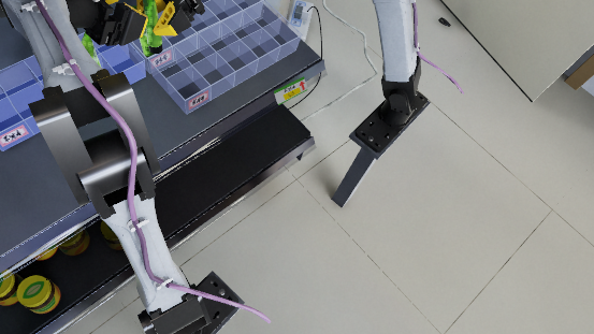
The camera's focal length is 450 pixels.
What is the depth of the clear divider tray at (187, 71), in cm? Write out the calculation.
Physical span ≈ 14.1 cm
Edge pixels: (210, 27), (242, 81)
Apparent span = √((242 − 210)² + (81 − 27)²) = 63 px
Depth = focal length × physical span ÷ apparent span = 450 × 14.1 ÷ 63 = 100.7 cm
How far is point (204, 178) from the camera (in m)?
1.188
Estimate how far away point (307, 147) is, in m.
1.300
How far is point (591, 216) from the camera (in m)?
1.498
